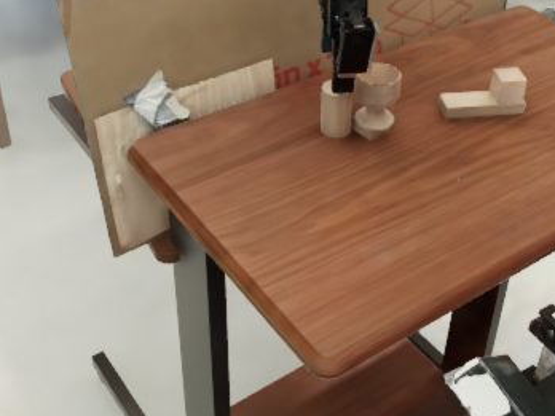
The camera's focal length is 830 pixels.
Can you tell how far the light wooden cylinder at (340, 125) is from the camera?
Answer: Depth: 0.851 meters.
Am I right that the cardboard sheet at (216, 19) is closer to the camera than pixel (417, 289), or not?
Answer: no
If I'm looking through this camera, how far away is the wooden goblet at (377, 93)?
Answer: The camera is 0.815 meters from the wooden goblet at (377, 93).
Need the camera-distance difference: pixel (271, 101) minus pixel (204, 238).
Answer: Around 0.160 meters deeper.
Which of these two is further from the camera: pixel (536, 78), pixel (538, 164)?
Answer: Pixel (536, 78) is the farther one.
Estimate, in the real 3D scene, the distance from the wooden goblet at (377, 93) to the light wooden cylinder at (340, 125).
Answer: ~0.057 meters
